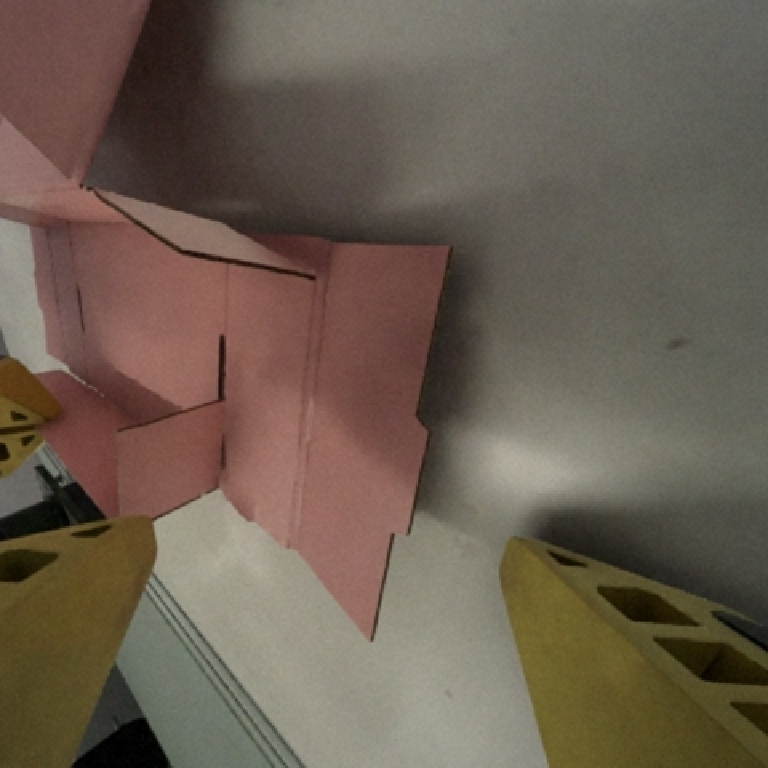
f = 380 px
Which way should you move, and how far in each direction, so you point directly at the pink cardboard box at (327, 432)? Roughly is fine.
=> 0 cm left / 2 cm up
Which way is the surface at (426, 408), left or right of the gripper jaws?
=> Right
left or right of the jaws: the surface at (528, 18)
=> Right
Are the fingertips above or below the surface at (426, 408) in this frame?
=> Below
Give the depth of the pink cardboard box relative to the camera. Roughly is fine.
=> ~10 cm
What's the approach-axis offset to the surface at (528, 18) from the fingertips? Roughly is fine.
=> ~2 cm
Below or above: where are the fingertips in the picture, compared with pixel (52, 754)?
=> Above
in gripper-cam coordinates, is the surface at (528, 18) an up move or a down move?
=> Up
